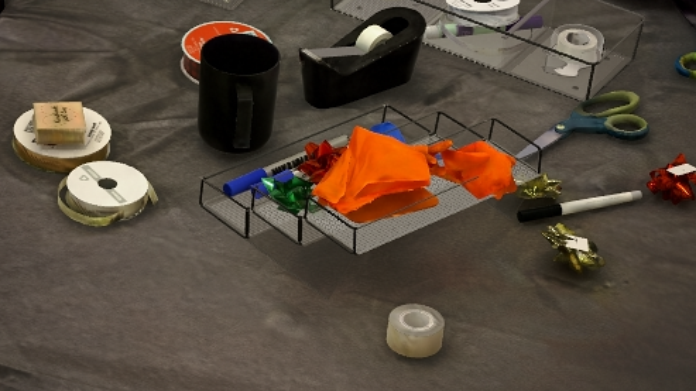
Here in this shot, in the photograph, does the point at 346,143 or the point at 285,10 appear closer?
the point at 346,143

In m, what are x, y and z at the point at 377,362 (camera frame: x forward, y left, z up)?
(3.285, -0.028, -0.159)

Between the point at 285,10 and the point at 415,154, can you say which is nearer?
the point at 415,154

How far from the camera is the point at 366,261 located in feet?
11.231

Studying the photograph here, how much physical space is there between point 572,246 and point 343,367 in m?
0.294

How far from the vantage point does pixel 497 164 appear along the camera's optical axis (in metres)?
3.375

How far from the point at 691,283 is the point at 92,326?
23.92 inches

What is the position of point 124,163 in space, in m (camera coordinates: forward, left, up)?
(3.535, 0.230, 0.033)

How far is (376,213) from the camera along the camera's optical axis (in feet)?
10.924

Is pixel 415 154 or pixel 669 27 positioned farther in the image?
pixel 669 27

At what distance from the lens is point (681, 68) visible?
3.766 m

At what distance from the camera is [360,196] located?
3316mm

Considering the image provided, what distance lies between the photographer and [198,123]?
356.8cm

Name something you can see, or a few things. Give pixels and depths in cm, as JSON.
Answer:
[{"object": "black tape dispenser", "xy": [331, 81], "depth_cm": 362.4}, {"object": "clear tape roll", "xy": [417, 335], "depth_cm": 328.2}, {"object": "orange cloth", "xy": [393, 172], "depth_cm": 331.0}, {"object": "black mug", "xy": [244, 61], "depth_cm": 358.1}]

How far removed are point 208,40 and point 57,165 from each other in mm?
280

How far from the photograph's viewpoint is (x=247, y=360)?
3.269m

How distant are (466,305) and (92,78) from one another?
53.8cm

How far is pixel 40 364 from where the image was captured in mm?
3233
